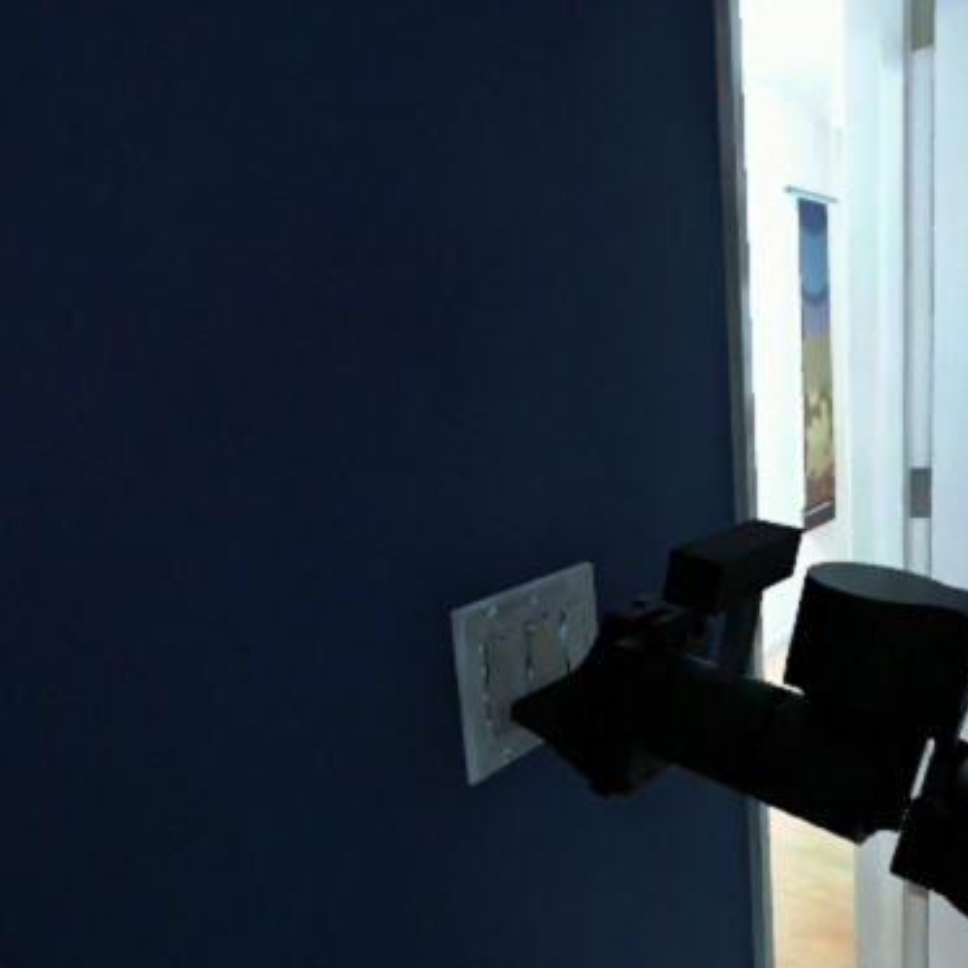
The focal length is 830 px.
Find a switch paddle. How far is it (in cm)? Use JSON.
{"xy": [500, 714], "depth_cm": 53.2}
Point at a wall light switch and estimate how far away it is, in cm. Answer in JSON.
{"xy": [537, 605], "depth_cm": 56.3}
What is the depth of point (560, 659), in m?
0.588
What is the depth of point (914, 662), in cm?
34.1
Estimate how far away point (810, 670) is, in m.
0.361
